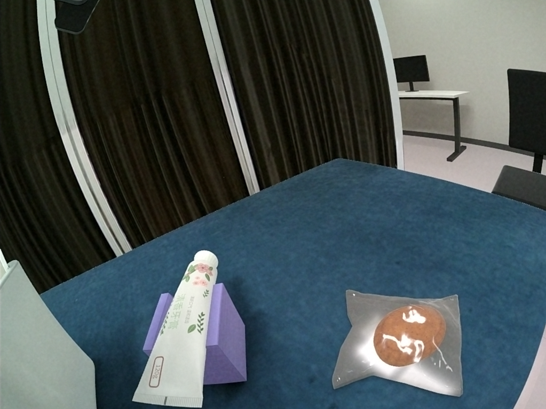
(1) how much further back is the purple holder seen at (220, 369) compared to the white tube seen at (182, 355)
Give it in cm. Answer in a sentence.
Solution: The additional distance from the camera to the purple holder seen at (220, 369), beyond the white tube seen at (182, 355), is 2.8 cm.
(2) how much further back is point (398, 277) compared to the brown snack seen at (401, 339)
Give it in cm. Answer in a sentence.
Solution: The additional distance from the camera to point (398, 277), beyond the brown snack seen at (401, 339), is 9.6 cm.
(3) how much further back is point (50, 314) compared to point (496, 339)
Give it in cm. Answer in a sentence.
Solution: The additional distance from the camera to point (50, 314), beyond point (496, 339), is 3.7 cm.
